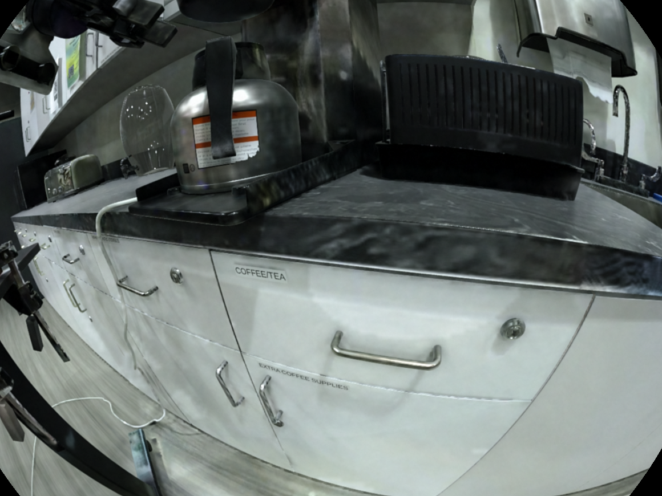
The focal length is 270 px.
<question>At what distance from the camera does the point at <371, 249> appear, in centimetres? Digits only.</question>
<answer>20.4</answer>
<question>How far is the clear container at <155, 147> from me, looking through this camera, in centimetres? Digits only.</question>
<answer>78.6</answer>
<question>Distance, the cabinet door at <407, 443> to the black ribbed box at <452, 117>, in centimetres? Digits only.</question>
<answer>45.6</answer>
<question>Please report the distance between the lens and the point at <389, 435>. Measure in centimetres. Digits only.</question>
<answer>33.0</answer>
